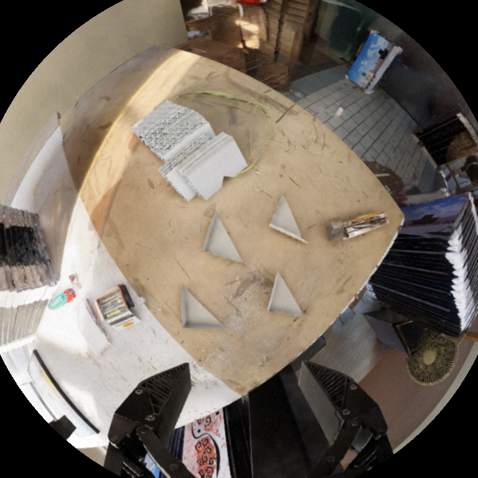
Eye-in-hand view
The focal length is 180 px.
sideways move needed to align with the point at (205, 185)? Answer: Left by 5.9 centimetres
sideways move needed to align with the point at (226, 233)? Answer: Left by 2.4 centimetres
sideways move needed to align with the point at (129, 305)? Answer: Left by 19.1 centimetres
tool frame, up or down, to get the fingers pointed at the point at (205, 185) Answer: Up
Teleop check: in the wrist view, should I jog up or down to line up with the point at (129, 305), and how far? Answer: Up by 1.5 centimetres
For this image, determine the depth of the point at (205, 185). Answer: 27.7 centimetres
